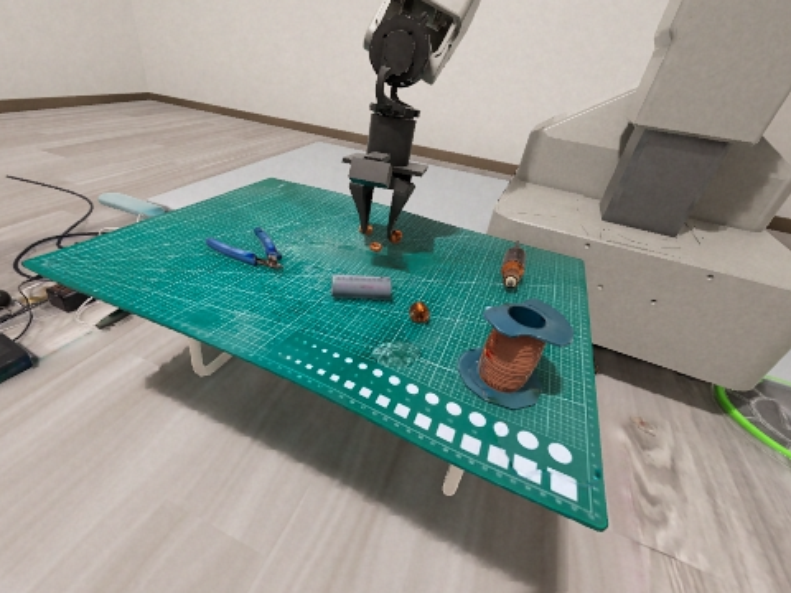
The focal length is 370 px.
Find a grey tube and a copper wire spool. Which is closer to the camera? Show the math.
Grey tube: at (376, 292), depth ≈ 41.9 cm
Copper wire spool: at (486, 368), depth ≈ 32.7 cm
Comparison: 32.7 < 41.9
Closer to the camera: copper wire spool
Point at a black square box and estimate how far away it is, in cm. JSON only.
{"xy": [0, 364], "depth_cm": 57.4}
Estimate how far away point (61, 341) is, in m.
0.670
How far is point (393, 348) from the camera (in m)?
0.360
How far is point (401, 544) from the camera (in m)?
0.456
